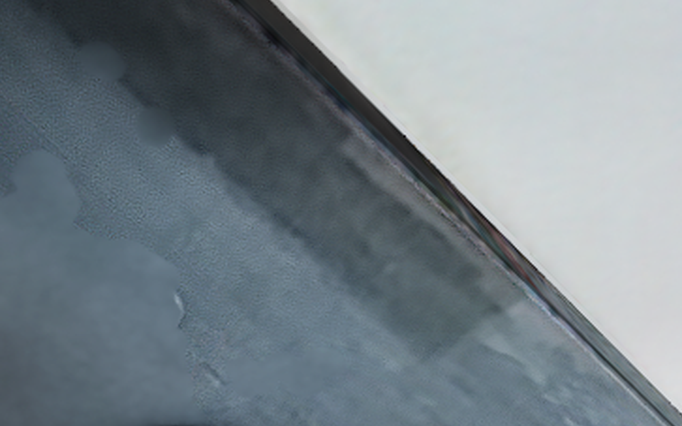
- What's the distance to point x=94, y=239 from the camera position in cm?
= 26.5
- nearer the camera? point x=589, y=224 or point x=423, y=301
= point x=589, y=224
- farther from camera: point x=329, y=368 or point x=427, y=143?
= point x=329, y=368
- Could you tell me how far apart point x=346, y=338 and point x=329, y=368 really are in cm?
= 1.1
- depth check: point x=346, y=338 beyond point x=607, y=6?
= yes
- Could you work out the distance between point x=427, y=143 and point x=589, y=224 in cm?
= 2.3
